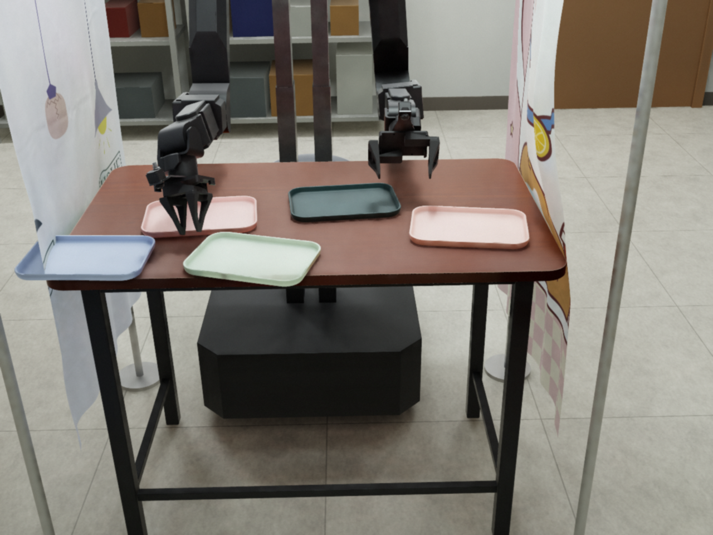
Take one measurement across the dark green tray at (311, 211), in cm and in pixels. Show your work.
Real size ≈ 23.8 cm
Edges: (289, 205), (398, 199)
Size in the image = √((398 - 289)² + (205 - 199)²) = 109 px
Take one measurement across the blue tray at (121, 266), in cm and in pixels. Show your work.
Real size ≈ 24.5 cm
Edges: (23, 258), (149, 258)
Size in the image = 149 - 23 = 126 px
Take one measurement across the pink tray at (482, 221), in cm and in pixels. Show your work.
Real size ≈ 23.8 cm
Edges: (410, 224), (528, 229)
Size in the image = √((528 - 410)² + (229 - 224)²) = 118 px
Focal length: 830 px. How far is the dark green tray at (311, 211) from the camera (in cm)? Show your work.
Depth = focal length · real size / size in the image = 830 · 23.8 / 109 = 181.2 cm
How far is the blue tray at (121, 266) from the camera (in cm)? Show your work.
Depth = focal length · real size / size in the image = 830 · 24.5 / 126 = 161.4 cm
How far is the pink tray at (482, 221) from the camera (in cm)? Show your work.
Depth = focal length · real size / size in the image = 830 · 23.8 / 118 = 167.4 cm
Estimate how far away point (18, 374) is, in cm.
255.4
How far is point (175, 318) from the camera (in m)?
2.84
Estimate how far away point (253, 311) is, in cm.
237.7
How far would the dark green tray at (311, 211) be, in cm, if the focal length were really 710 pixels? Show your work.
Depth = focal length · real size / size in the image = 710 · 23.8 / 109 = 155.0 cm
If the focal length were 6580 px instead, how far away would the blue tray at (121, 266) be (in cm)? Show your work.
Depth = focal length · real size / size in the image = 6580 · 24.5 / 126 = 1279.4 cm
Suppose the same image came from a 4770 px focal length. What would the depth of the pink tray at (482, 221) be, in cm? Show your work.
Depth = focal length · real size / size in the image = 4770 · 23.8 / 118 = 962.1 cm
